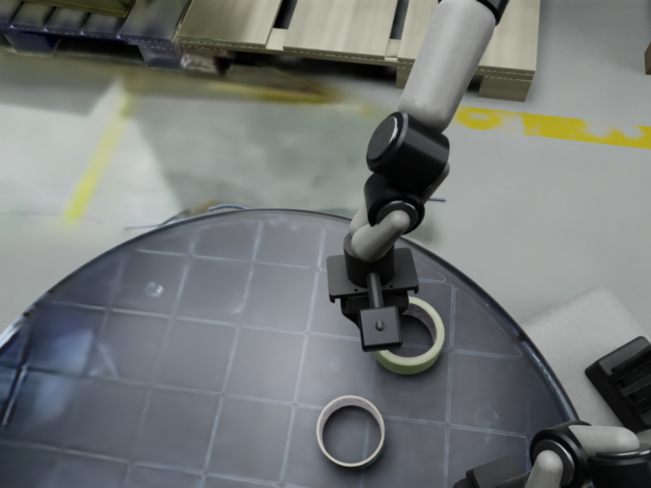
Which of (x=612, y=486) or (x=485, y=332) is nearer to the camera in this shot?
(x=612, y=486)

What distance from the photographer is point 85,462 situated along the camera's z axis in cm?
74.5

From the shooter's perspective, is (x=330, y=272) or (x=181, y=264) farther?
(x=181, y=264)

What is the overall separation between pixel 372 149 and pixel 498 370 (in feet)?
1.30

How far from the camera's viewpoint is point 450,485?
69.8 cm

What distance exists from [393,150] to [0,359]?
68.3 centimetres

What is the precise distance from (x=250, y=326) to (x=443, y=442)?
312 mm

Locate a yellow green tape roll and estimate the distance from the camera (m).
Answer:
(387,359), 0.729 m

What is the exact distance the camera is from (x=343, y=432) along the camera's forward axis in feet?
2.42

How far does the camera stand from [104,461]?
74.4cm

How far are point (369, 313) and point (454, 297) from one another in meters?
0.28

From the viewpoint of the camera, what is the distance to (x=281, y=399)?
763 millimetres

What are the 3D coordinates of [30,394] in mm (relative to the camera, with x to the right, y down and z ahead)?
(-423, 216, 795)

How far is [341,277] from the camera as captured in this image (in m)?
0.64

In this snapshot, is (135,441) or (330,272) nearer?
(330,272)

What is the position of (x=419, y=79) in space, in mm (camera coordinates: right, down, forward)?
(88, -155, 519)

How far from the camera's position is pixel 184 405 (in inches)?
30.30

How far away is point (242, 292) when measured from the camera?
2.760ft
